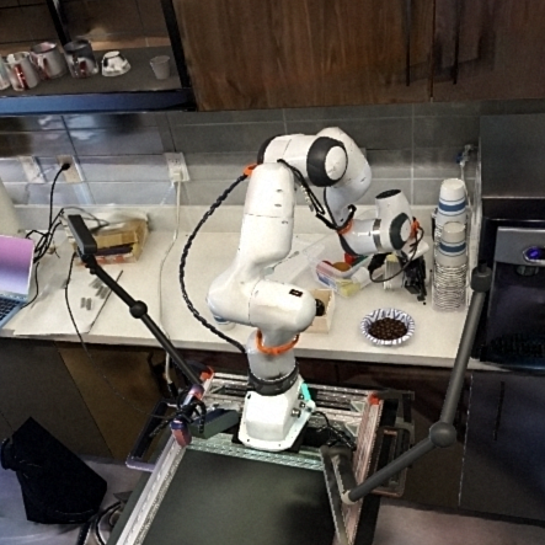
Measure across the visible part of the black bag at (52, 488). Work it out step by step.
Physical span: about 45.2 cm
Edges: (1, 444), (88, 519)
Span in the image = sqrt((88 - 1)^2 + (519 - 444)^2) = 115 px
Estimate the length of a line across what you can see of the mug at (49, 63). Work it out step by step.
Physical span: about 11.9 cm
Edges: (41, 43), (55, 78)
Span in the image = sqrt((55 - 41)^2 + (78 - 43)^2) = 38 px
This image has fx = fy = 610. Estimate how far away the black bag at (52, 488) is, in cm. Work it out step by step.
Depth = focal length * physical span / span in the image = 610 * 45.2 / 115 = 239.8 cm
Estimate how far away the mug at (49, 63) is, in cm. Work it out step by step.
Depth = focal length * physical span / span in the image = 610 * 11.9 / 38 = 191.0 cm
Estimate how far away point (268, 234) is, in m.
1.27
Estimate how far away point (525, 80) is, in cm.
138.3
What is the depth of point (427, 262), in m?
1.99
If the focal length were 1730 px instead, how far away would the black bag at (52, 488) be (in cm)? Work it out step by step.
Depth = focal length * physical span / span in the image = 1730 * 45.2 / 115 = 680.0 cm
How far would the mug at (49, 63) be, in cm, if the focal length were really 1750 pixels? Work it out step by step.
Depth = focal length * physical span / span in the image = 1750 * 11.9 / 38 = 548.0 cm
